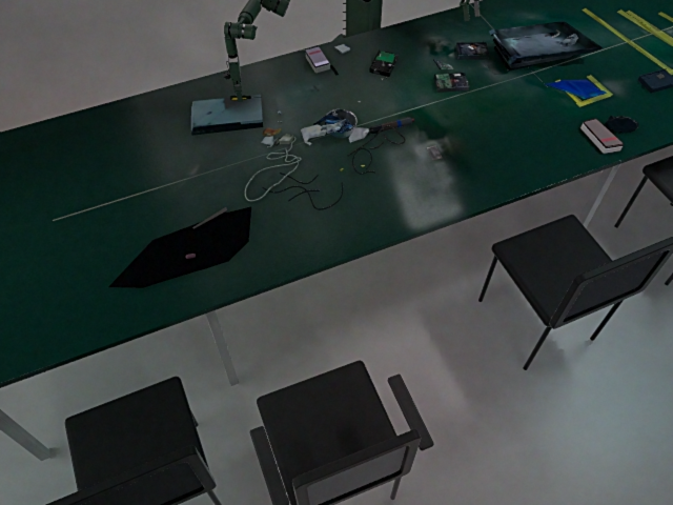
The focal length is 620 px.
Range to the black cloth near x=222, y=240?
The camera is separated from the black cloth near x=222, y=240 by 2.40 metres.
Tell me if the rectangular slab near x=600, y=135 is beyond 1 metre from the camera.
Yes
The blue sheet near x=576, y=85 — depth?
The distance from the camera to the blue sheet near x=576, y=85 is 2.90 metres.
